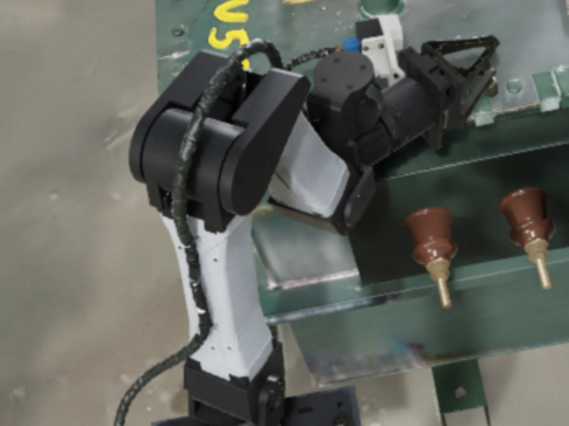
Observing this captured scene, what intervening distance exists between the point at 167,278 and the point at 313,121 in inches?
46.08

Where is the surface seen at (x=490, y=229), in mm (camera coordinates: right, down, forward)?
(248, 20, 1395)

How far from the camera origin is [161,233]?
2244mm

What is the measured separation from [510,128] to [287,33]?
0.287 metres

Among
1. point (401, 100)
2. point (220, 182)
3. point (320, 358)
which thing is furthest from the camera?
point (320, 358)

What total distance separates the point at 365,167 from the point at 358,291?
0.522 meters

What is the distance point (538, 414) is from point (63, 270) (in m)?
0.943

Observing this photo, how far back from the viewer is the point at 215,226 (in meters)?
0.856

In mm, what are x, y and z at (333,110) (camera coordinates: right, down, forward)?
(44, -93, 1035)

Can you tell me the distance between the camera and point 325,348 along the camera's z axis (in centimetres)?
179.6

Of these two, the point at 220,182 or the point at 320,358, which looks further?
the point at 320,358

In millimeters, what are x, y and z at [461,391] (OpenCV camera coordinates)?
(298, 300, 1947)

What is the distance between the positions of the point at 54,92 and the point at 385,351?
106.3 centimetres

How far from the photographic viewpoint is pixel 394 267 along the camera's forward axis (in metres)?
1.447

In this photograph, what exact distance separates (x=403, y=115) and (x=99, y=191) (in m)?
1.311

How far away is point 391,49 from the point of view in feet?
3.816

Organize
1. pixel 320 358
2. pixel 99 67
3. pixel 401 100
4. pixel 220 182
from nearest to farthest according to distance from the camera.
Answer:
pixel 220 182 → pixel 401 100 → pixel 320 358 → pixel 99 67

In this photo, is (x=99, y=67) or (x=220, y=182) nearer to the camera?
(x=220, y=182)

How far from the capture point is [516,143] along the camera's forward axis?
4.332 feet

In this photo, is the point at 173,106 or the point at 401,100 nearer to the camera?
the point at 173,106

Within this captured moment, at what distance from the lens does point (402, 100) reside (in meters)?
1.120

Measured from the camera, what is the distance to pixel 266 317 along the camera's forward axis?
1.592m

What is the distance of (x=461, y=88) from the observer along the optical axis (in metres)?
1.115
